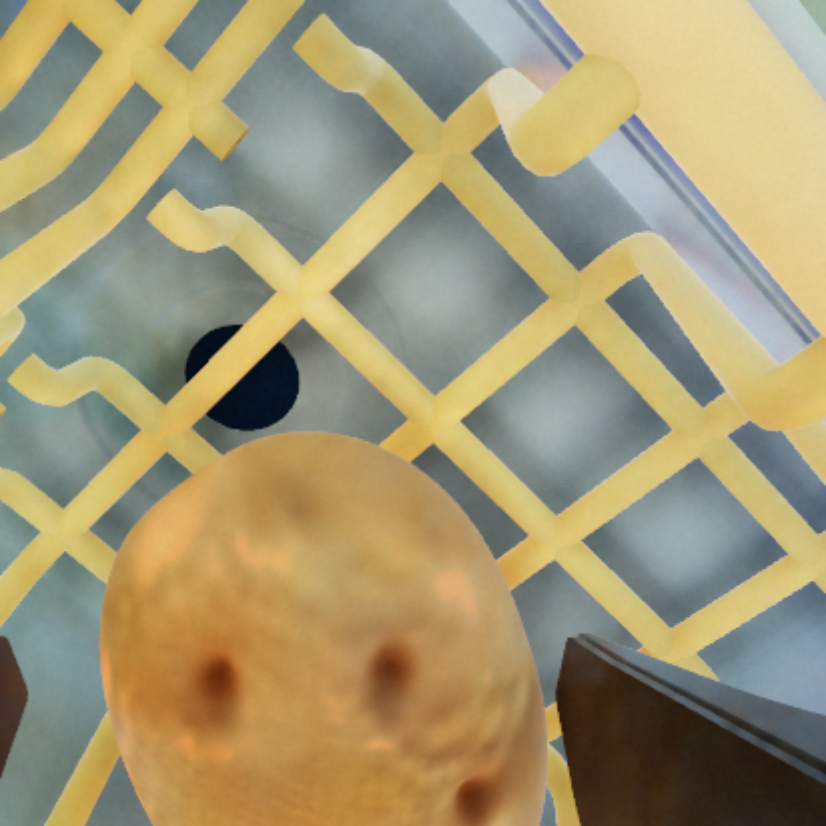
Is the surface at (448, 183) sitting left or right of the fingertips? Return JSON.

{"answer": "right"}

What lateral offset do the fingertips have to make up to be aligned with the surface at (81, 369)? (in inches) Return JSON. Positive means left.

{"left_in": 1.1}

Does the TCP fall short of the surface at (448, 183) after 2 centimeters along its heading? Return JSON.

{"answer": true}

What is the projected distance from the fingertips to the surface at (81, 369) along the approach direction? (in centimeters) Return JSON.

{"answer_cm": 2.9}

